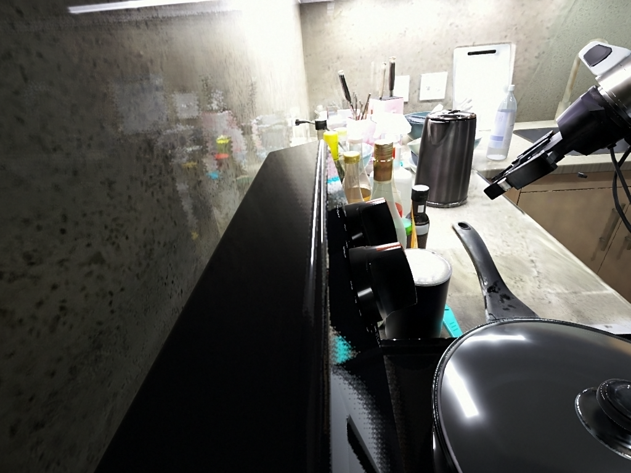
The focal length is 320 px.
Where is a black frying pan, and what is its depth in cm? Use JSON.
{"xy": [504, 305], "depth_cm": 39.9}
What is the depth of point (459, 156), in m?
0.83
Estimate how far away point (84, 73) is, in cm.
15.4
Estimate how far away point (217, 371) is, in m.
0.10
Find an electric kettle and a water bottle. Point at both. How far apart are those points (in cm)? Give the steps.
Electric kettle: pixel (447, 138), depth ≈ 81.2 cm
Water bottle: pixel (503, 121), depth ≈ 112.4 cm
Difference across the image ≈ 35.7 cm
Depth difference = 112.4 - 81.2 = 31.2 cm
Straight-line distance = √(difference across the image² + depth difference²) = √(35.7² + 31.2²) = 47.4 cm
